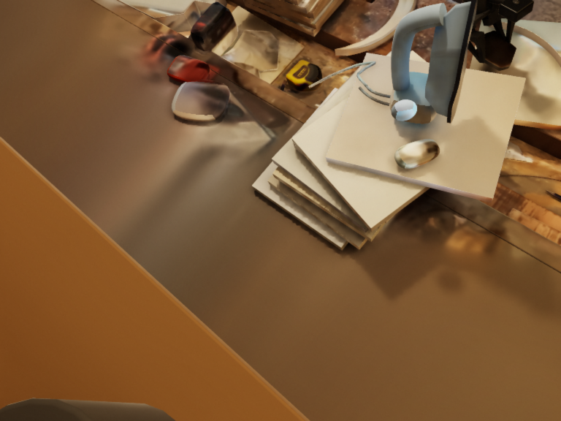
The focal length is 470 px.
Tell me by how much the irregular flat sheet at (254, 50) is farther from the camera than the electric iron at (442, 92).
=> 20.9 inches
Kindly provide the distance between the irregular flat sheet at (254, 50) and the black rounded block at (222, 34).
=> 3.8 inches
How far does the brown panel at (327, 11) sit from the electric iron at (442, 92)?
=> 22.2 inches
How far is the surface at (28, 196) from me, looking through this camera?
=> 19.1 inches
